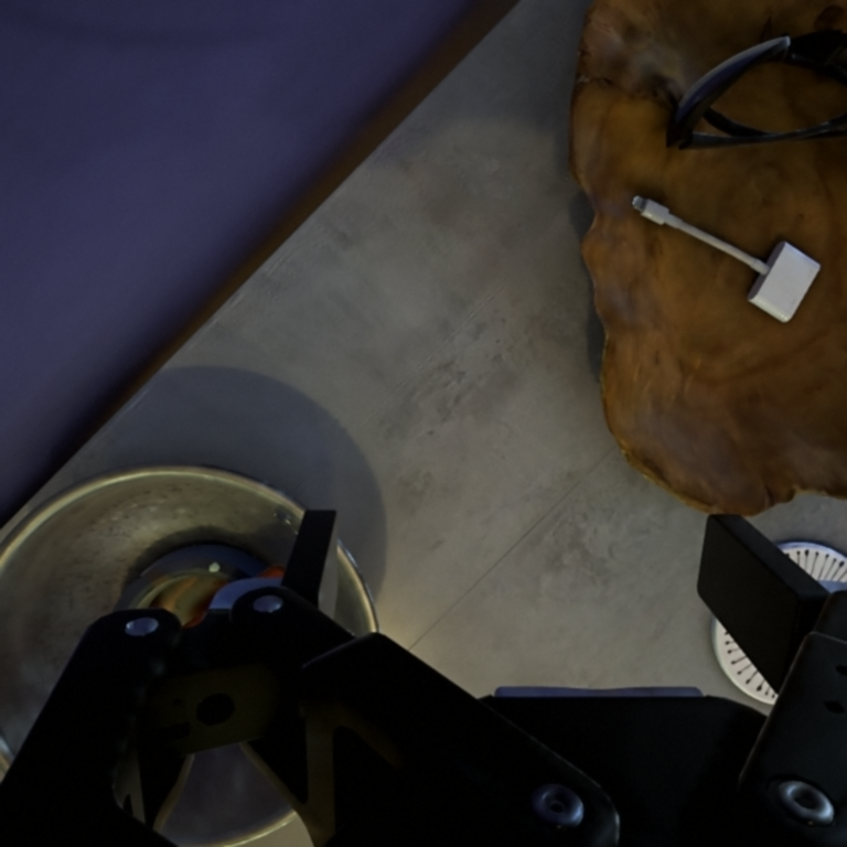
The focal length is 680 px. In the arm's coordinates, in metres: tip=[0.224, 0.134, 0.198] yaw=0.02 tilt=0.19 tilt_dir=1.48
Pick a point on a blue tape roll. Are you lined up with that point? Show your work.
Blue tape roll: pixel (186, 560)
Where the gripper would land: (436, 424)
Error right in the picture ~ -0.139 m
Error up in the picture ~ -0.073 m
Picture right, in the arm's axes = (cos(yaw), sin(yaw)) = (cos(0.02), sin(0.02)) = (1.000, 0.020)
Picture up, in the arm's axes = (-sin(yaw), cos(yaw)) = (-0.020, 1.000)
Move = error right * picture right + error up * picture up = -0.139 * (1.000, 0.020) + (-0.073) * (-0.020, 1.000) = (-0.138, -0.076) m
New position = tip + move = (0.224, 0.134) + (-0.138, -0.076) = (0.086, 0.058) m
Length of the move = sqrt((-0.138)**2 + (-0.076)**2) = 0.158 m
Lined up (within 0.02 m)? 0.158 >= 0.02, so no
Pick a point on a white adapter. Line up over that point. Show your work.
White adapter: pixel (778, 278)
Where the gripper would land: (436, 424)
Error right in the picture ~ 0.190 m
Error up in the picture ~ 0.088 m
Picture right, in the arm's axes = (cos(yaw), sin(yaw)) = (cos(0.02), sin(0.02)) = (1.000, 0.020)
Picture up, in the arm's axes = (-sin(yaw), cos(yaw)) = (-0.020, 1.000)
Move = error right * picture right + error up * picture up = 0.190 * (1.000, 0.020) + 0.088 * (-0.020, 1.000) = (0.188, 0.092) m
New position = tip + move = (0.224, 0.134) + (0.188, 0.092) = (0.412, 0.226) m
Length of the move = sqrt(0.188**2 + 0.092**2) = 0.209 m
Lined up already (within 0.02 m)? 0.209 >= 0.02, so no
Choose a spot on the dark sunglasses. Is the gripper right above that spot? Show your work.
Dark sunglasses: pixel (828, 43)
Where the gripper would land: (436, 424)
Error right in the picture ~ 0.184 m
Error up in the picture ~ 0.197 m
Picture right, in the arm's axes = (cos(yaw), sin(yaw)) = (cos(0.02), sin(0.02)) = (1.000, 0.020)
Picture up, in the arm's axes = (-sin(yaw), cos(yaw)) = (-0.020, 1.000)
Move = error right * picture right + error up * picture up = 0.184 * (1.000, 0.020) + 0.197 * (-0.020, 1.000) = (0.180, 0.201) m
New position = tip + move = (0.224, 0.134) + (0.180, 0.201) = (0.404, 0.335) m
Length of the move = sqrt(0.180**2 + 0.201**2) = 0.270 m
Lined up (within 0.02 m)? 0.270 >= 0.02, so no
